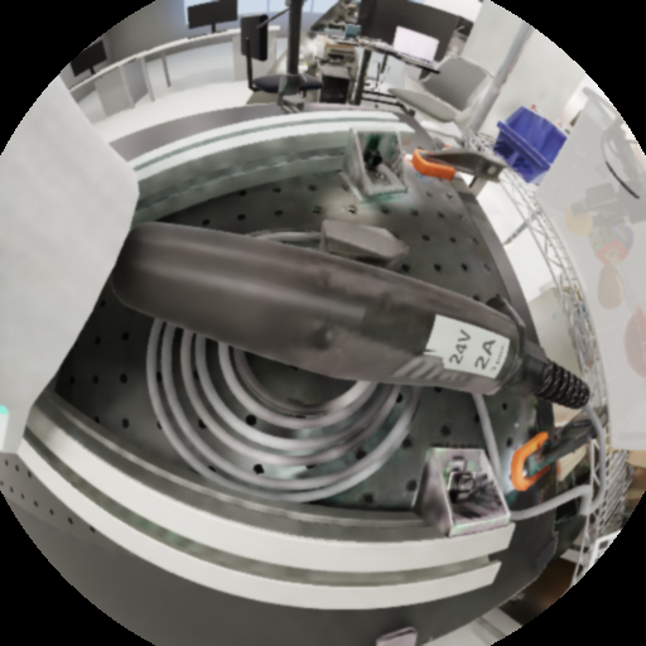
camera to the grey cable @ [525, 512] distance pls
3.0 inches
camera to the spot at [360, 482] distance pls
4.2 inches
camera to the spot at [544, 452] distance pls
4.1 inches
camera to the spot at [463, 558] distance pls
2.5 inches
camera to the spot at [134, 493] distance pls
2.4 inches
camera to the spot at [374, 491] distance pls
4.2 inches
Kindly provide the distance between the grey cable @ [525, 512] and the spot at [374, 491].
3.6 inches
